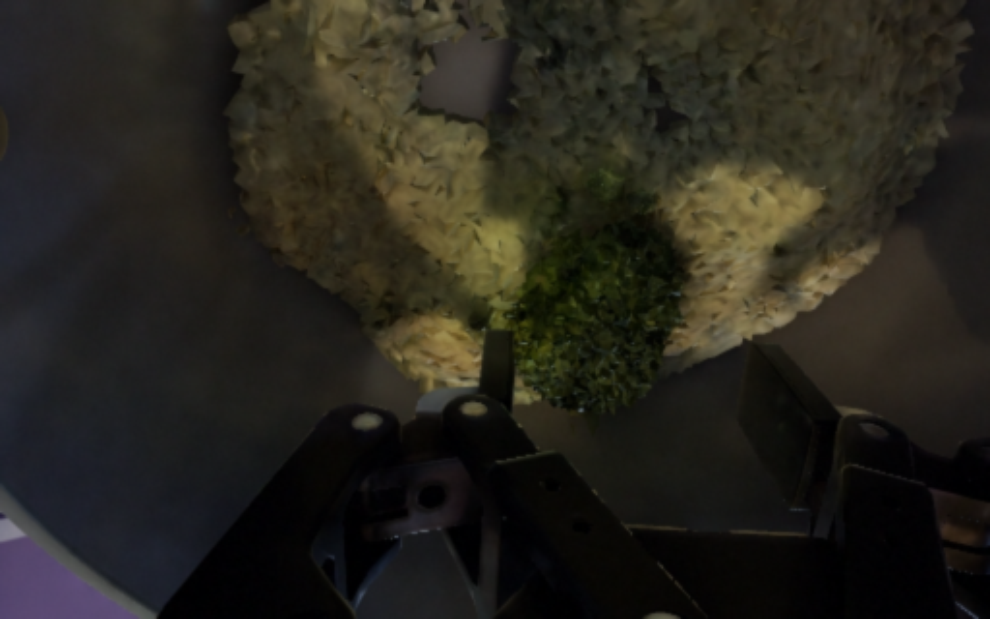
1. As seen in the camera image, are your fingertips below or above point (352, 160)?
below
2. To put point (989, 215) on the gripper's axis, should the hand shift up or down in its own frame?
up
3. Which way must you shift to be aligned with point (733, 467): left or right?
right
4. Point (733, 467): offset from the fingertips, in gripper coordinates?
3.4 cm to the right, 3.4 cm down, 0.6 cm forward
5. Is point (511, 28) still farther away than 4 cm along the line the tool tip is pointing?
no
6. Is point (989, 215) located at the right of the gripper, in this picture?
yes
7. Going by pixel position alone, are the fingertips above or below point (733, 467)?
above
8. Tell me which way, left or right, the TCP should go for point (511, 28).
left
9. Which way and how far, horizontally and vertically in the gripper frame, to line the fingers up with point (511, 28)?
2.9 cm to the left, 7.9 cm up
